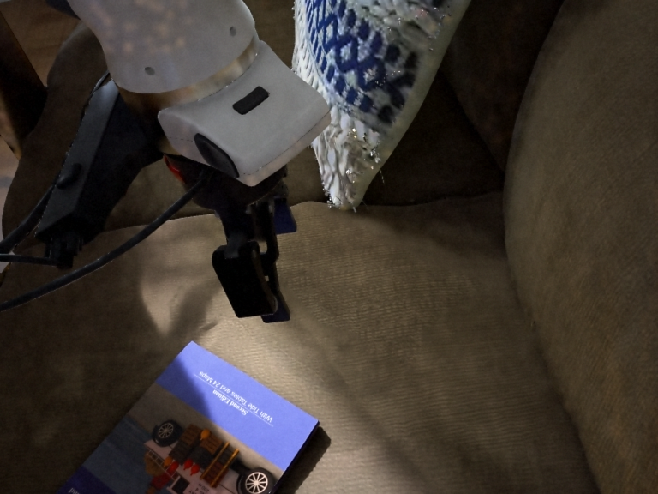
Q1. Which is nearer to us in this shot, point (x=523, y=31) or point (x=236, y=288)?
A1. Point (x=236, y=288)

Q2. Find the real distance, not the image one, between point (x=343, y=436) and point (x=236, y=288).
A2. About 20.7 centimetres

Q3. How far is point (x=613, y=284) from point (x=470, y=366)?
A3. About 17.1 centimetres

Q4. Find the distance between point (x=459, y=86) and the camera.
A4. About 76.5 centimetres

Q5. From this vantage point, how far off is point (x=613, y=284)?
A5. About 44.8 centimetres

